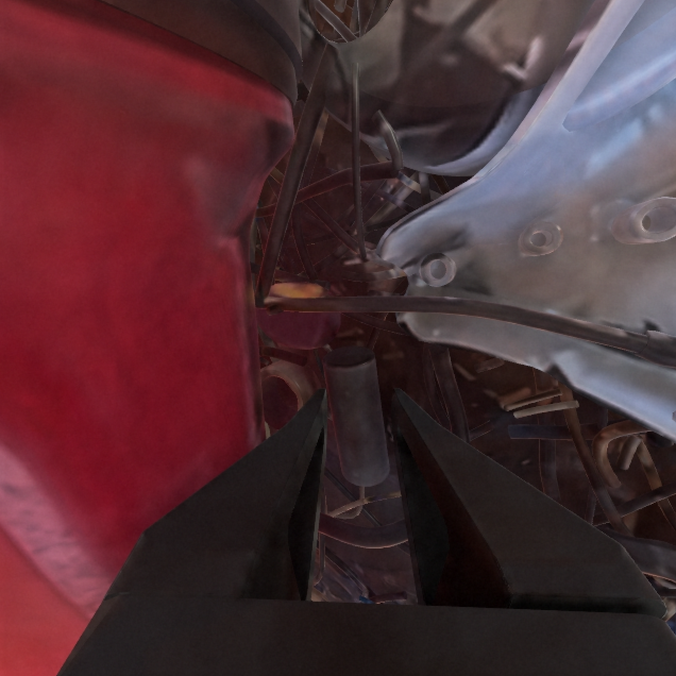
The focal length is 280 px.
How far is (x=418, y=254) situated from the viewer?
0.082m

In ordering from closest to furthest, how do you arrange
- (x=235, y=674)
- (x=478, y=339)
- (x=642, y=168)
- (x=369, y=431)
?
(x=235, y=674) → (x=642, y=168) → (x=478, y=339) → (x=369, y=431)

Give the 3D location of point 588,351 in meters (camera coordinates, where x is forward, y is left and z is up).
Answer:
(0.068, -0.060, -0.003)

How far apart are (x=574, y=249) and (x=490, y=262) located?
0.018 m

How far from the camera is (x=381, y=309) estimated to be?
0.254 feet

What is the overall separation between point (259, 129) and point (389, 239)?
3.6cm

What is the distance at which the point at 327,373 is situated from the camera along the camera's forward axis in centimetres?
11.7

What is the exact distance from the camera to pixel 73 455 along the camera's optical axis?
39 millimetres

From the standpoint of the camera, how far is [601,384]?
66mm

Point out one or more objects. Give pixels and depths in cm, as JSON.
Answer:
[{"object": "grey cylinder", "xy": [353, 382], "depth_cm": 11.2}]

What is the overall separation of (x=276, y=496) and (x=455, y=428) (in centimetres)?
7.8

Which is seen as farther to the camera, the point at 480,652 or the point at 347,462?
the point at 347,462

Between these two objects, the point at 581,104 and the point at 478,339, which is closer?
the point at 581,104

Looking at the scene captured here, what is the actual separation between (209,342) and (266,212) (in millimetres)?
74

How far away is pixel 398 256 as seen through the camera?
8.1cm

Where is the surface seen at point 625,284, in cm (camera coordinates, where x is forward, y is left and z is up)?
(6.8, -6.8, 1.3)

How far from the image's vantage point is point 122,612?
3.4cm

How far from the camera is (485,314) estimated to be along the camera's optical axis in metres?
0.071
